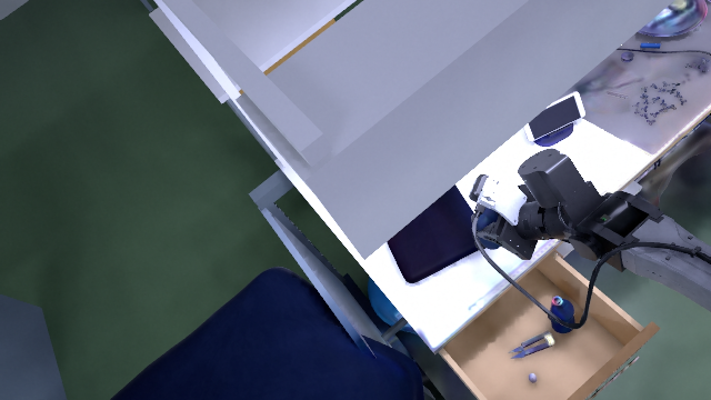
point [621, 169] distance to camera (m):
0.895
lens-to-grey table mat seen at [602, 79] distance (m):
0.999
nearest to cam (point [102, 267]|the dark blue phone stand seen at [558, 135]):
dark blue phone stand seen at [558, 135]
